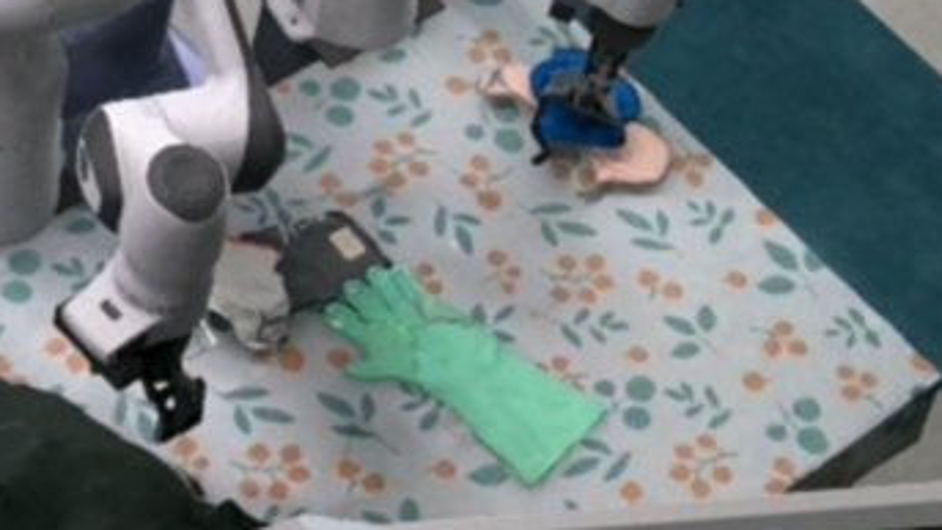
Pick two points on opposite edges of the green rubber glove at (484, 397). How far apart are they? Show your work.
Actual size: about 26.6 cm
Endpoints: (354, 306), (566, 455)
Apparent size = sqrt((566 - 354)^2 + (455 - 306)^2) = 259 px
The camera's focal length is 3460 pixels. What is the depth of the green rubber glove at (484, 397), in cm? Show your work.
Distance = focal length * actual size / apparent size = 3460 * 26.6 / 259 = 355.4 cm
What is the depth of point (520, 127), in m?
3.77
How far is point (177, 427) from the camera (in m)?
3.09
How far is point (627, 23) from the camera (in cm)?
356.3
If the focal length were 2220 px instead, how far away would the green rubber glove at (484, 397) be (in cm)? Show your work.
Distance = focal length * actual size / apparent size = 2220 * 26.6 / 259 = 228.0 cm
